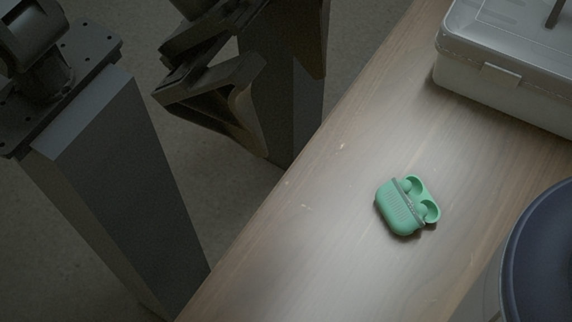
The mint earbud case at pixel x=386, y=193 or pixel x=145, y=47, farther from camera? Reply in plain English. That's pixel x=145, y=47.
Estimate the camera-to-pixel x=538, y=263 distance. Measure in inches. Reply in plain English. 12.6 inches or so.
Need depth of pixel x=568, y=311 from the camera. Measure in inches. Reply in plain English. Maybe 12.1 inches.
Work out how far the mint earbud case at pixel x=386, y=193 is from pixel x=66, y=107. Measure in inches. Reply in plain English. Just about 15.2 inches.
